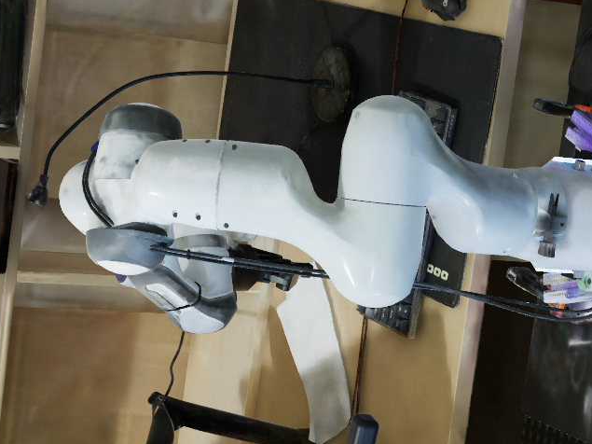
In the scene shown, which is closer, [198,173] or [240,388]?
[198,173]

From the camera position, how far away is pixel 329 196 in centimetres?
313.6

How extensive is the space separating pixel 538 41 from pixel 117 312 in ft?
3.080

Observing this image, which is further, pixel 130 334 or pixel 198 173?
pixel 130 334

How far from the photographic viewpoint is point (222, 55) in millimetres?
3446

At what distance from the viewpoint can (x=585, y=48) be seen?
103.16 inches

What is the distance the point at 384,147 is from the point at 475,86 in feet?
1.864

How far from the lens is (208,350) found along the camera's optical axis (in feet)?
11.300

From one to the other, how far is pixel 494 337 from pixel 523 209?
155.0 centimetres

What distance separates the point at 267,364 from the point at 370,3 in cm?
66.1

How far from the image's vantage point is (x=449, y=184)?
2.298m

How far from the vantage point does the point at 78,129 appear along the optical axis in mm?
3336

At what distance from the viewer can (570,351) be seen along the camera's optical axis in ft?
8.573

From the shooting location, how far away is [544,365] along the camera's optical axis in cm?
266.2

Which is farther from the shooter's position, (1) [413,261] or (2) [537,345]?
(2) [537,345]

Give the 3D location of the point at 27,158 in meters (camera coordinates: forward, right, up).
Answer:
(3.041, -0.429, 0.102)

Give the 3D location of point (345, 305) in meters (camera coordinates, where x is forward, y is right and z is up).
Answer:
(3.080, 0.080, -0.135)
